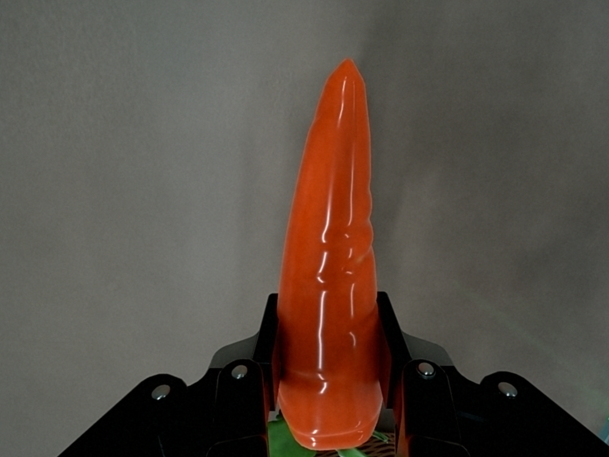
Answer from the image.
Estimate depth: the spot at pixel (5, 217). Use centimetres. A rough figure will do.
21
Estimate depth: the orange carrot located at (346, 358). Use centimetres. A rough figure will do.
10
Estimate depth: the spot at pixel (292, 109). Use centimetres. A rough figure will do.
19
